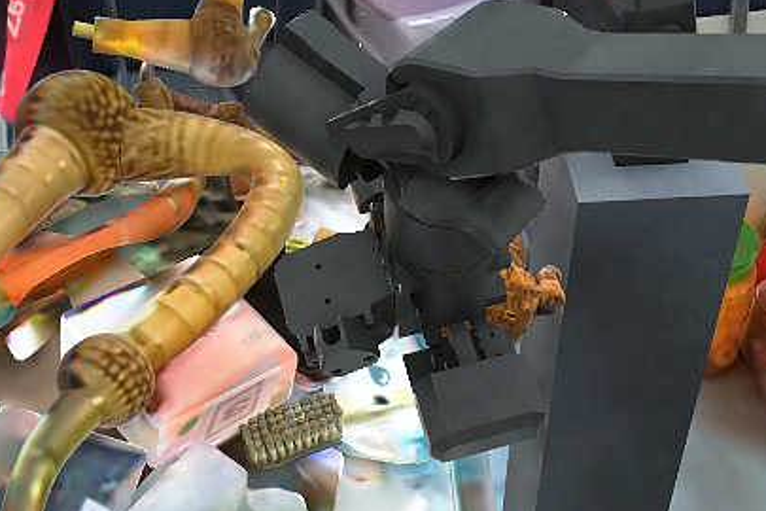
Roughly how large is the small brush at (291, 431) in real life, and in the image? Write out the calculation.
True size ≈ 6.4 cm
Endpoints: (244, 447), (343, 414)
Apparent size = √((343 − 244)² + (447 − 414)²) = 104 px
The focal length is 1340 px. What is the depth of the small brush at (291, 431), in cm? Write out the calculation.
Depth = focal length × true size / apparent size = 1340 × 6.4 / 104 = 82.5 cm
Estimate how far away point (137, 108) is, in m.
0.965
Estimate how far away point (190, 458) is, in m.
0.806
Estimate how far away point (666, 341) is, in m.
1.183
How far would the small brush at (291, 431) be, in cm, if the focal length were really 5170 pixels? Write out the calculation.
Depth = focal length × true size / apparent size = 5170 × 6.4 / 104 = 318.2 cm
